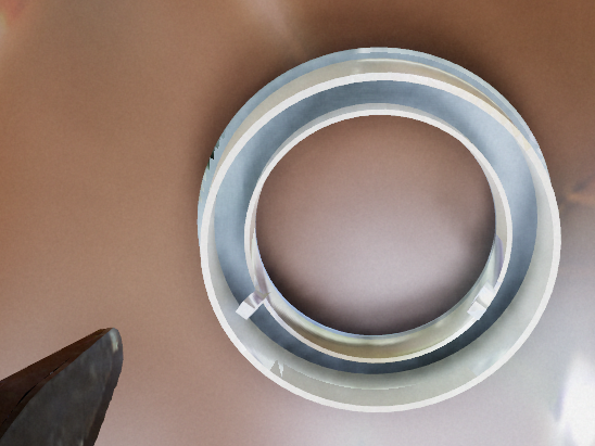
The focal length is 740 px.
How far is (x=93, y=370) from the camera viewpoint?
118mm

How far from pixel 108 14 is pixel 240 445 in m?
0.112

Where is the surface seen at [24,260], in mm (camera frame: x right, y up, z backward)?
(-66, -9, -183)

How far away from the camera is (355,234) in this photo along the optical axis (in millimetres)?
177

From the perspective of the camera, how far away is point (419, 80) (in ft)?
0.477

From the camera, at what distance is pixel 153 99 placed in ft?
0.556

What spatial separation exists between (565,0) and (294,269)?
0.284 ft

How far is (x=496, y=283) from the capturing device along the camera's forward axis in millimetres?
166

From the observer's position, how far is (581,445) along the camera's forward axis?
0.192 m

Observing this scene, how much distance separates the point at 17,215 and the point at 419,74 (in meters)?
0.100

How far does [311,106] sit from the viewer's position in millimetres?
164

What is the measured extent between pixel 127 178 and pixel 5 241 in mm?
34

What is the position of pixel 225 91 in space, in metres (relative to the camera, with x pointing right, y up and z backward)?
(-0.016, 0.030, -0.168)

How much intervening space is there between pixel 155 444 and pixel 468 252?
0.095 m

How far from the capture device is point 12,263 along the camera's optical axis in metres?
0.183

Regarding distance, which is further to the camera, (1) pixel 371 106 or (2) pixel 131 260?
(2) pixel 131 260

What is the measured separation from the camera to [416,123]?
169 mm

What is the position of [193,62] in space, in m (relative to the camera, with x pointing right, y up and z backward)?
(-0.023, 0.036, -0.167)

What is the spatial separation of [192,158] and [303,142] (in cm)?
2.6

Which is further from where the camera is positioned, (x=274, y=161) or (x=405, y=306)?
(x=405, y=306)
